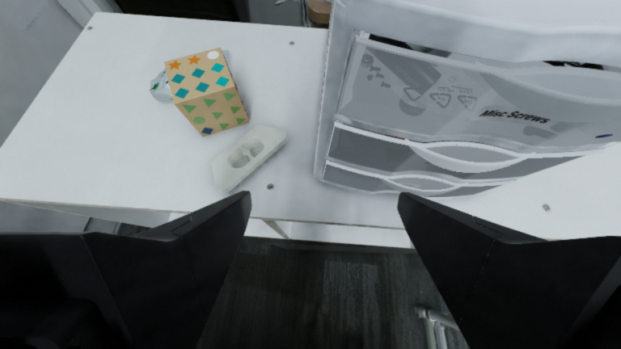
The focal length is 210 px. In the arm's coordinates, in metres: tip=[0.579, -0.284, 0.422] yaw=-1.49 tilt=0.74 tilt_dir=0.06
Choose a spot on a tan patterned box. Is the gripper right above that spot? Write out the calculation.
Tan patterned box: at (189, 80)
Where the gripper would land: (308, 242)
Error right in the picture ≈ -0.123 m
Error up in the picture ≈ 0.128 m
Picture right, in the arm's axes = (cos(yaw), sin(yaw)) = (cos(-1.49), sin(-1.49)) = (0.081, -0.997)
Picture up, in the arm's axes = (-sin(yaw), cos(yaw)) = (0.997, 0.081)
Move = error right × picture right + error up × picture up = -0.123 × (0.081, -0.997) + 0.128 × (0.997, 0.081) = (0.118, 0.133) m
Goal = tip + move = (0.579, -0.284) + (0.118, 0.133) = (0.697, -0.151) m
Distance to move = √(0.118² + 0.133²) = 0.178 m
Lined up (within 0.02 m)? 0.178 ≥ 0.02, so no
